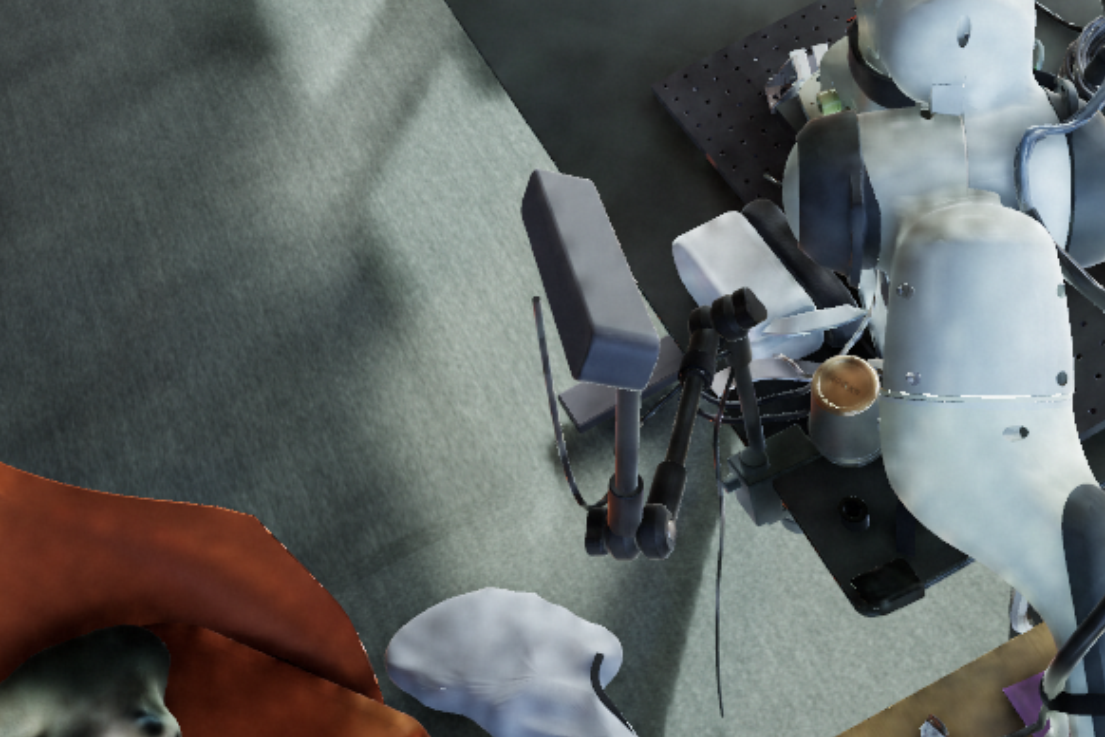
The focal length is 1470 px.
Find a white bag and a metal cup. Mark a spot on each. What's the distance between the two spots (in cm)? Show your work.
White bag: at (504, 644), depth: about 201.6 cm
Metal cup: at (847, 378), depth: about 122.9 cm
Gap in the image plane: about 55.7 cm
Depth gap = 201.6 - 122.9 = 78.7 cm
Total distance = sqrt(gap in the image plane^2 + depth gap^2) = sqrt(55.7^2 + 78.7^2) = 96.4 cm
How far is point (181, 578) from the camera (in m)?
1.651
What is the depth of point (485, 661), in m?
2.003
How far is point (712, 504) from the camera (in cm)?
220.0
